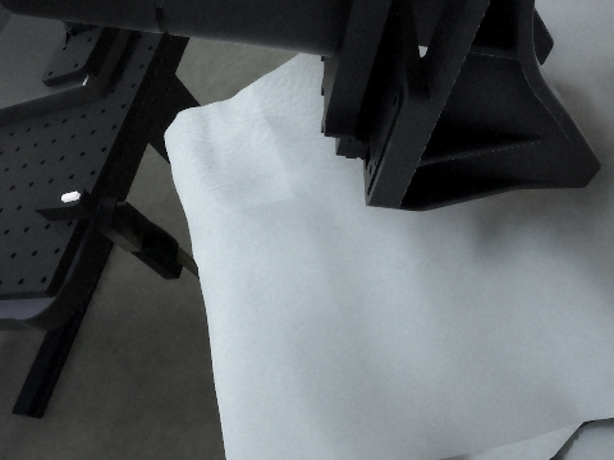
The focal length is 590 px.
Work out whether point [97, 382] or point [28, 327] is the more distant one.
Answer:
point [97, 382]
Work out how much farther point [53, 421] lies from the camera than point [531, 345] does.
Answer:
1294 millimetres
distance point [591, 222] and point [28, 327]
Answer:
492 millimetres
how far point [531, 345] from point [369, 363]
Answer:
56 millimetres
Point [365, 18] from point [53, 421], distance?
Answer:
1586 millimetres
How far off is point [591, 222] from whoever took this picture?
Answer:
219 millimetres
